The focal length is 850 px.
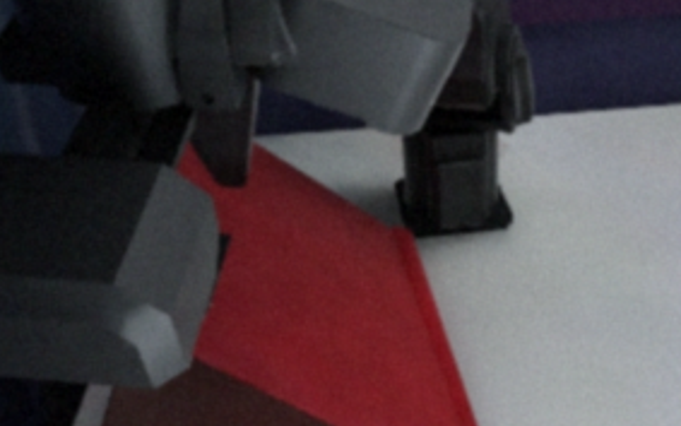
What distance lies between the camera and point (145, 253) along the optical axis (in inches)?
6.76

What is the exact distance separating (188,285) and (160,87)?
0.055 meters

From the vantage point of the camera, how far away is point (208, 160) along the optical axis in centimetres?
31.6

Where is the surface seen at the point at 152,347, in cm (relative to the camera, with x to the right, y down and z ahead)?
(-3.7, 2.7, 17.1)

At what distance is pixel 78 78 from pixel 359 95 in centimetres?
6.7

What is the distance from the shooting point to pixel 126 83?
207 mm

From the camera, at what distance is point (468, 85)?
432 mm

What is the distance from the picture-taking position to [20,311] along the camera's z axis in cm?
16.6

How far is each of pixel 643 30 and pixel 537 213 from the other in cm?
23.2

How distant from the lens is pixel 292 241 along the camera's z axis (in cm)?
39.0

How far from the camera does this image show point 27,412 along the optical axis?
0.412 m

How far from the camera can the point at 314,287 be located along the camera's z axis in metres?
0.365

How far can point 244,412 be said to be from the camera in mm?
368

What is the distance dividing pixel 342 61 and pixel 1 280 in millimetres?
86

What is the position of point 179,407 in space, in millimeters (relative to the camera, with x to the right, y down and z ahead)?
(-70, 85, 375)

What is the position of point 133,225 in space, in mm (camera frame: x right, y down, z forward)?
(-41, 3, 174)
